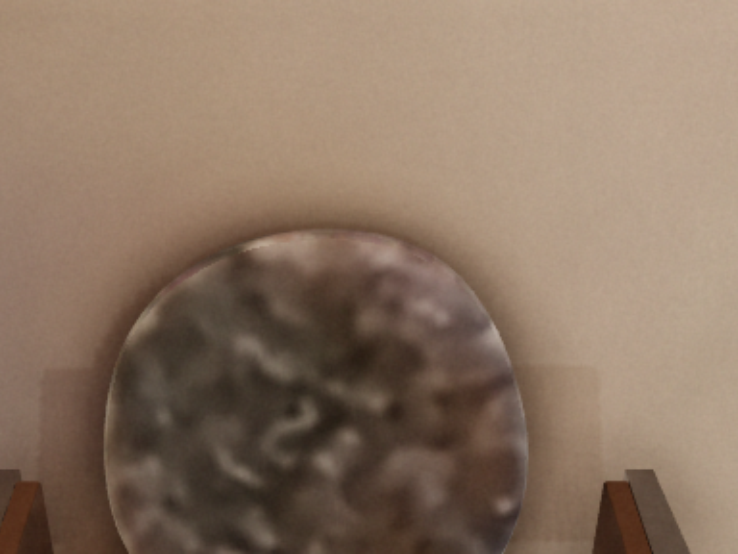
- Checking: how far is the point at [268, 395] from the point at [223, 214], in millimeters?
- 27 mm
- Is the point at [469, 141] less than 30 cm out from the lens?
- yes
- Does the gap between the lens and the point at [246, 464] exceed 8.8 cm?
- yes
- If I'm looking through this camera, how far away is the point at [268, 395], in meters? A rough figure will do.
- 0.16 m
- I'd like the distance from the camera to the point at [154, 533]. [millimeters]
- 165 mm
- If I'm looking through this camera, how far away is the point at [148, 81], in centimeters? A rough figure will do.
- 16 cm
